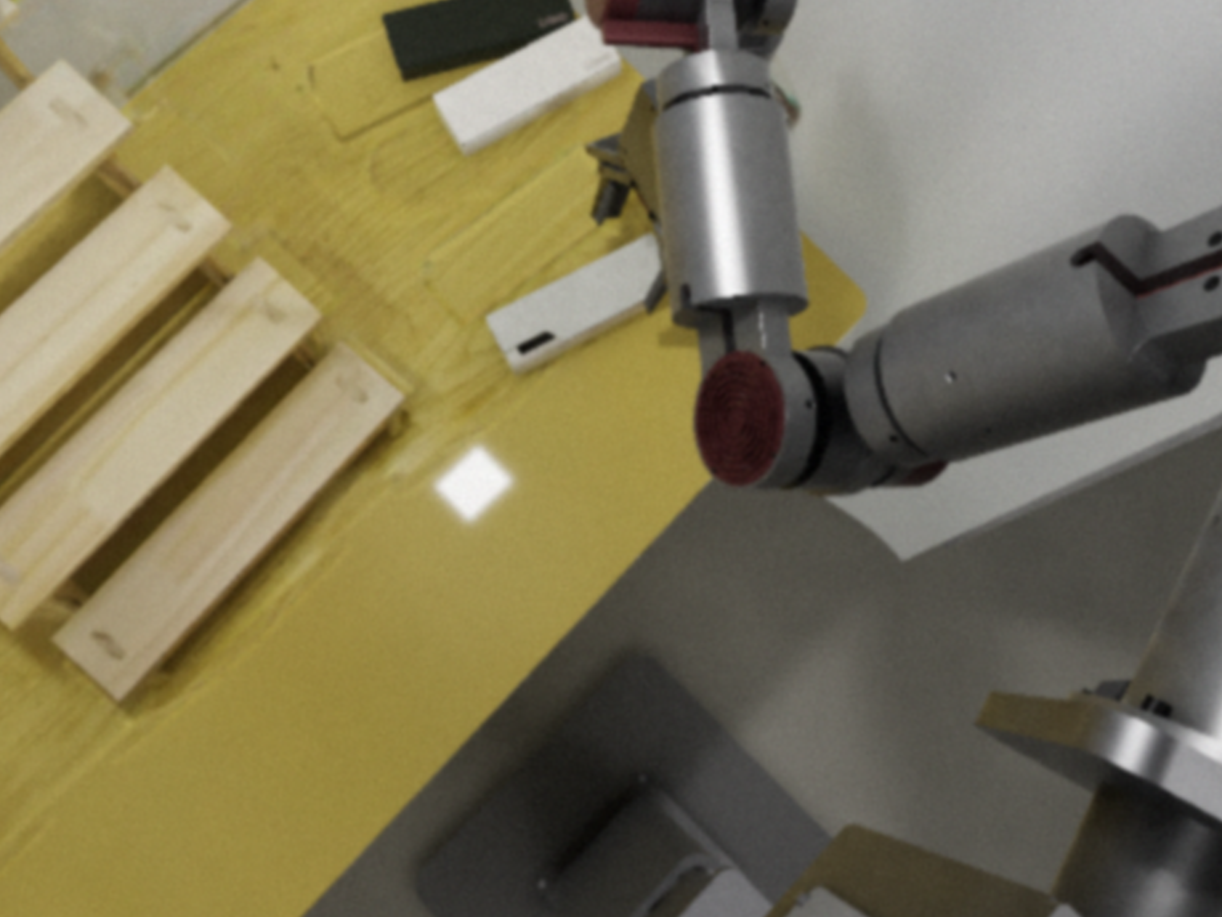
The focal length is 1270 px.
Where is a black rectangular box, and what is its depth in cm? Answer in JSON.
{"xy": [476, 41], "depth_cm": 109.1}
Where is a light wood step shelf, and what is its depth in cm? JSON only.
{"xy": [346, 402], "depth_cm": 98.3}
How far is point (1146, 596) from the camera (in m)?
1.835
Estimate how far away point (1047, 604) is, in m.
1.817
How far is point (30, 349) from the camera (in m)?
0.849
